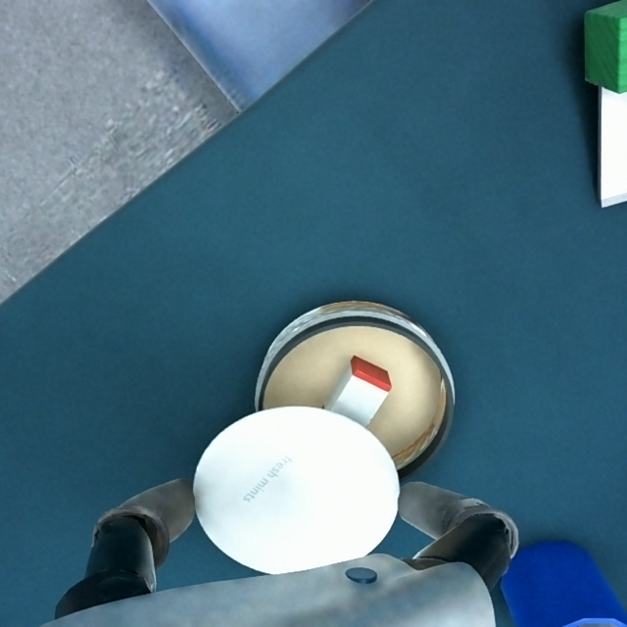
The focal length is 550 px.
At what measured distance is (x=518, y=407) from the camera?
0.757 feet

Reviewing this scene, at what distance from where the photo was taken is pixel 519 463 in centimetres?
24.0

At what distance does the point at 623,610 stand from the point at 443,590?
0.562ft

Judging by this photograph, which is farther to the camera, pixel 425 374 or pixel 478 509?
pixel 425 374

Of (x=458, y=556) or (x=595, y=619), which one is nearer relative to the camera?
(x=458, y=556)

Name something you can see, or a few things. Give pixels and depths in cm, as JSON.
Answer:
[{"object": "white round tin cover", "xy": [244, 486], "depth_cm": 19.5}]

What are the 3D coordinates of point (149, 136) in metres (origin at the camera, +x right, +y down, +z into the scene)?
(-0.269, -0.290, 0.899)

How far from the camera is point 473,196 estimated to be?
0.658 ft

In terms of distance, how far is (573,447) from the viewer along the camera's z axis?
237 millimetres

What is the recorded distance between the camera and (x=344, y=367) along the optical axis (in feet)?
0.729

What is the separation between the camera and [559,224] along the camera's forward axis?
0.670ft

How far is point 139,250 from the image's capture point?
8.22 inches

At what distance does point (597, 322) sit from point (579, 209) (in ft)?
0.154

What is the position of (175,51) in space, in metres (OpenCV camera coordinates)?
(-0.214, -0.408, 0.856)

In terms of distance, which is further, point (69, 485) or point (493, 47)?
point (69, 485)

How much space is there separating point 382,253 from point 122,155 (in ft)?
2.678

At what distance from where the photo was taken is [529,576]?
24.2cm

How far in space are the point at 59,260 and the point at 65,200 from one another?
2.645ft
